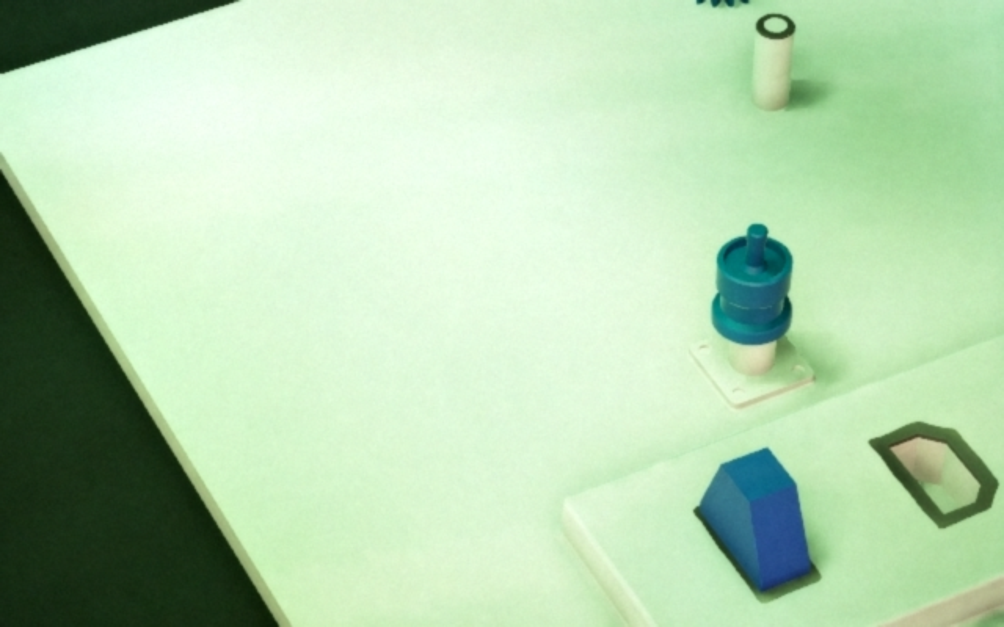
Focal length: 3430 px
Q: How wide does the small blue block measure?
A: Maybe 0.9 inches.
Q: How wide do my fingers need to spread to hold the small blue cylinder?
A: Just about 0.5 inches.
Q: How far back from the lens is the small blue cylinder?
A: Close to 24.0 inches.
